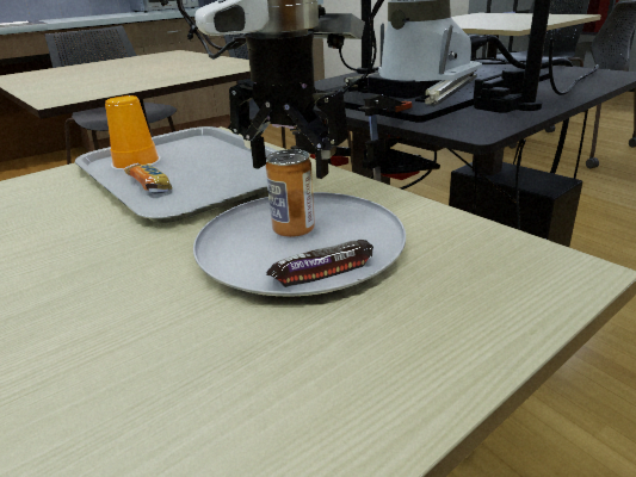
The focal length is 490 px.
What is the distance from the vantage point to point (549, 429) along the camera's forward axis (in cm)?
122.4

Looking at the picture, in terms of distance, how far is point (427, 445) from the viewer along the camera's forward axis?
35.9 cm

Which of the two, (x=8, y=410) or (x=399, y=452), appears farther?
(x=8, y=410)

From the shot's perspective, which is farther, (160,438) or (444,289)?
(444,289)

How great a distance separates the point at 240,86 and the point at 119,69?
68.87 inches

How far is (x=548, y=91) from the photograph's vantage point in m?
0.992

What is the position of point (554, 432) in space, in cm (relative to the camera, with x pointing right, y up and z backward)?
(57.8, -47.4, -121.7)

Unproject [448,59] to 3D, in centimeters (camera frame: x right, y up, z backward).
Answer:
(25.0, 34.5, -95.3)

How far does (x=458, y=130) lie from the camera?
79.5cm

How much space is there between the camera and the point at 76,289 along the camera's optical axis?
1.867 ft

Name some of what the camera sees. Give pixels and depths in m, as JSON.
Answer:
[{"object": "orange plastic cup", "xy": [130, 150], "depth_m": 0.902}, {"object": "dark wrapped snack bar", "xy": [321, 259], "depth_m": 0.557}, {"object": "orange yellow snack bar", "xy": [147, 172], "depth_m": 0.820}, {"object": "orange soda can", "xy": [282, 179], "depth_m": 0.599}]

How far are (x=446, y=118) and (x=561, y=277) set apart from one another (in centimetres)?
40.9

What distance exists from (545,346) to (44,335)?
48.2 cm

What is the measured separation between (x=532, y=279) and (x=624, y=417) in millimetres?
973

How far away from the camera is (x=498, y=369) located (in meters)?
0.423

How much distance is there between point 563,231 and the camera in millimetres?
1302

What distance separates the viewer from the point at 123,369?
0.446 metres

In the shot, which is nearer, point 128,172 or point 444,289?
point 444,289
